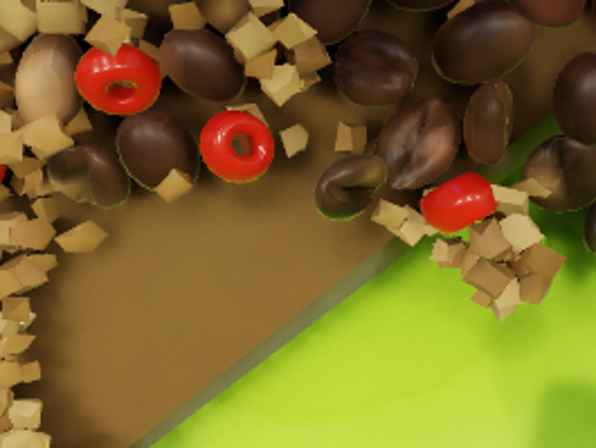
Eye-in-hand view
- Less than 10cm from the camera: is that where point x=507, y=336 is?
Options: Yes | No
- No
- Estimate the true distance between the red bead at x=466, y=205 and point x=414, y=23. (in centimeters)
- 1.8cm
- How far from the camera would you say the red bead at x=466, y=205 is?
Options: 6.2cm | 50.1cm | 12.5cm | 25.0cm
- 12.5cm
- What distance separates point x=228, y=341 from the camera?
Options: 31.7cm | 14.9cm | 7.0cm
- 14.9cm
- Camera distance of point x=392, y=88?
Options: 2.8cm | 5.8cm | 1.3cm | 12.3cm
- 12.3cm
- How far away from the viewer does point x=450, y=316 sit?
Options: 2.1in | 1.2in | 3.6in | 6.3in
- 6.3in
